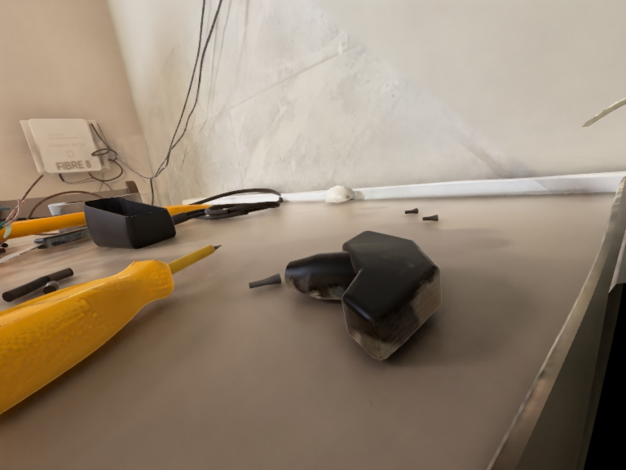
Am I right that the black plastic casing near [115, 231] is closer to the camera than the white cable trunking strip near [587, 184], or not?
Answer: no
Please report how much more distance separates the camera from the small knife near [69, 237] than from the yellow screwdriver near [36, 338].
Answer: 9.2 in
Say the depth of the black connector near [388, 270].
Answer: 2.7 in
Find the depth of the spot at [298, 268].
Answer: 3.5 in
What's the camera's distance to the spot at [508, 139]?
Answer: 9.7 in
Which is at less depth: the spot at [188, 279] or the spot at [421, 55]?
Answer: the spot at [188, 279]
Work out how far the black plastic casing near [115, 231] is from the white cable trunking strip near [587, 184].
Answer: 14.6 in
